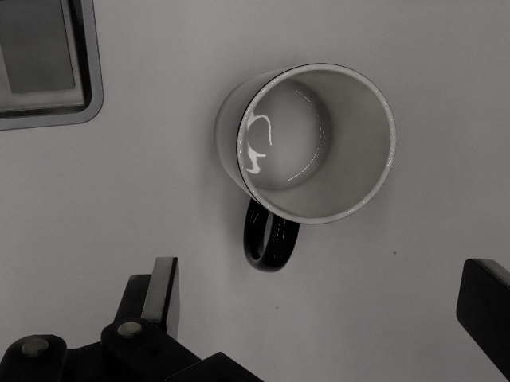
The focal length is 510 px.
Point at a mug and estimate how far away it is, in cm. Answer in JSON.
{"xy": [325, 146], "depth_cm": 34.7}
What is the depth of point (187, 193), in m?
0.353
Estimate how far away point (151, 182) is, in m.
0.349
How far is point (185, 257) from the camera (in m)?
0.361
